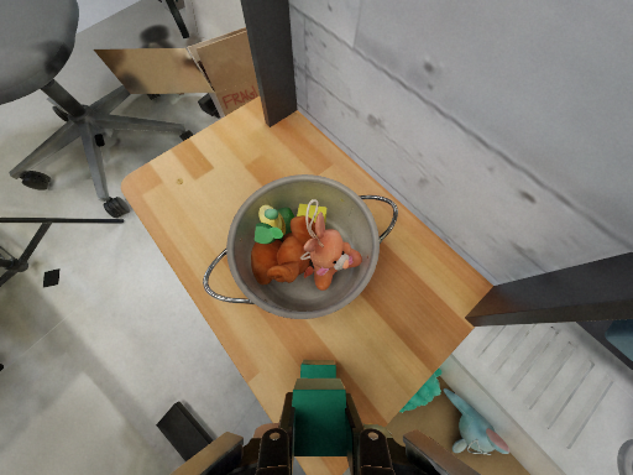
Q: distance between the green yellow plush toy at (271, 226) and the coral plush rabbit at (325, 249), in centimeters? around 5.6 centimeters
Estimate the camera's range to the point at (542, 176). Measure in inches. around 5.9 inches
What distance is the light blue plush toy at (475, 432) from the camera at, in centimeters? around 26.4 centimeters
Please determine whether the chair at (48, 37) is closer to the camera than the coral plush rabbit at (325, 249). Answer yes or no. no
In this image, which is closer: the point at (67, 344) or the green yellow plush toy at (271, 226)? the green yellow plush toy at (271, 226)
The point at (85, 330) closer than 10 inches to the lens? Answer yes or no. no
